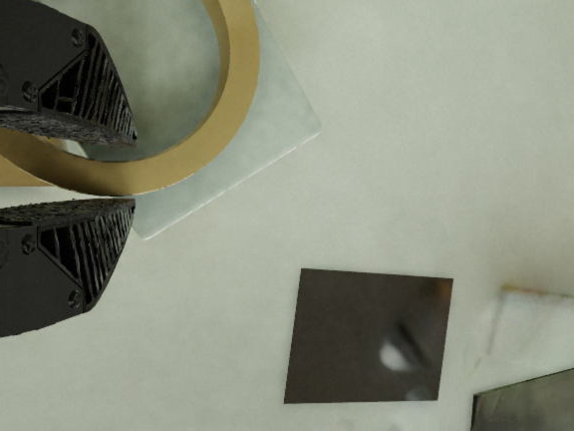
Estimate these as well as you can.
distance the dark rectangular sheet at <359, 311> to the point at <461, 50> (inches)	7.3
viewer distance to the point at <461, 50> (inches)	14.7
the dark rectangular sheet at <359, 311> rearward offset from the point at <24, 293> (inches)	9.0
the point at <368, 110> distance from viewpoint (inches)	14.0
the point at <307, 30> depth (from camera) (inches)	13.4
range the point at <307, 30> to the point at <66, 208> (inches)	8.7
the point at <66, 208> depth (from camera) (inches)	6.4
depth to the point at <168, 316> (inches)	12.7
